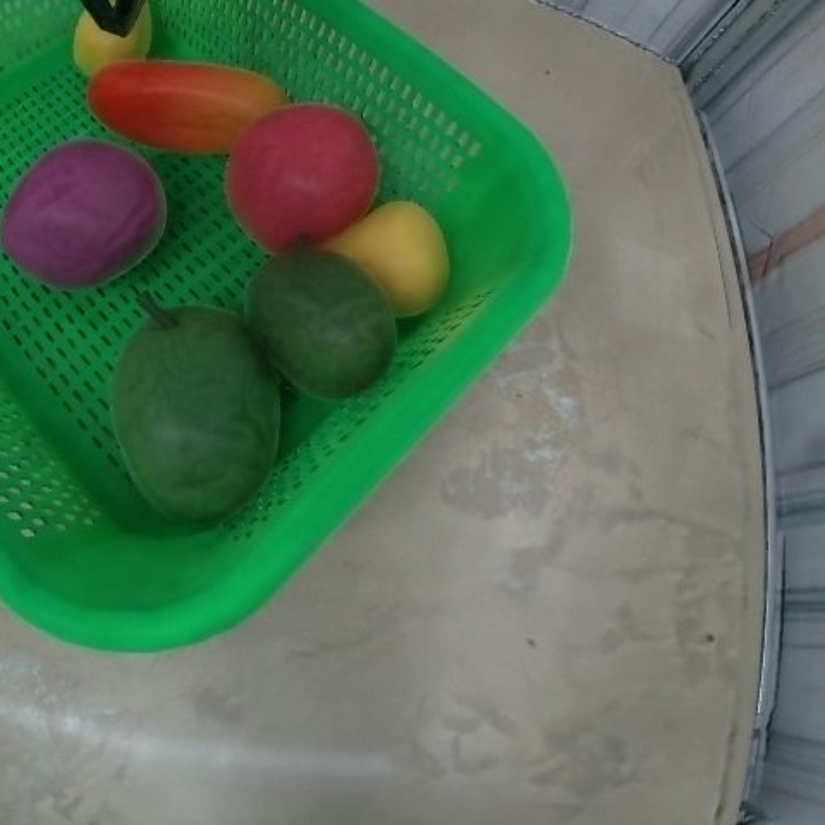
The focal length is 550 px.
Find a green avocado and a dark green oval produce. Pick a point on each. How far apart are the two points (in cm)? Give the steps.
Green avocado: at (320, 325), depth: about 19.8 cm
Dark green oval produce: at (191, 392), depth: about 18.0 cm
Offset in the image plane: about 5.0 cm
Depth offset = 19.8 - 18.0 = 1.8 cm
Distance = sqrt(offset in the image plane^2 + depth offset^2) = sqrt(5.0^2 + 1.8^2) = 5.3 cm
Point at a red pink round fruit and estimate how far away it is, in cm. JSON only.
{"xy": [299, 153], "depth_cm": 21.3}
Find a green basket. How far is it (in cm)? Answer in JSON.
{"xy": [525, 243], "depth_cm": 21.1}
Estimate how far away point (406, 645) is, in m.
0.245
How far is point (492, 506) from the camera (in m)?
0.274
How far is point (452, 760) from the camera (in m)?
0.235
